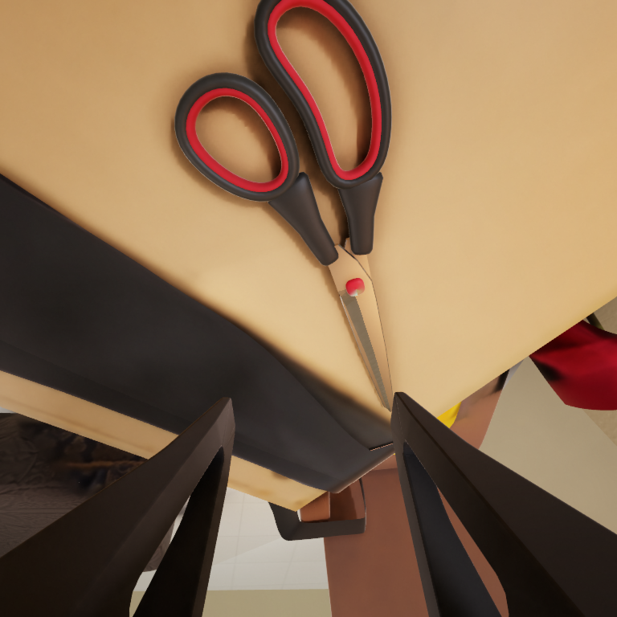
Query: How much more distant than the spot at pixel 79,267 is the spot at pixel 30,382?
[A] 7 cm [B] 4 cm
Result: B
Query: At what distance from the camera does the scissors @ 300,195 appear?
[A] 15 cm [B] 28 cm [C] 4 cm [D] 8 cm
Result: A
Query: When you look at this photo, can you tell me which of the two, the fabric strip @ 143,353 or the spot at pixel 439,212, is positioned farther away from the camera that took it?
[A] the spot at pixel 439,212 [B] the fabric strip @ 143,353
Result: B
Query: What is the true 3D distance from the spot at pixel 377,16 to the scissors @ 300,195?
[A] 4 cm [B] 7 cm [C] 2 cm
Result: B
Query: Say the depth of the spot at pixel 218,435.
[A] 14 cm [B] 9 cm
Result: B
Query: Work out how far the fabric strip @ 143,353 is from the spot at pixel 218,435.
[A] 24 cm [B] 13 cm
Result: B
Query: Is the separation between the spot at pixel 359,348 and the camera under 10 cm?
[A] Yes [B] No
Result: B
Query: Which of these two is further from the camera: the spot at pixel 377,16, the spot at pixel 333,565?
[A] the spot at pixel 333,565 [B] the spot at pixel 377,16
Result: A
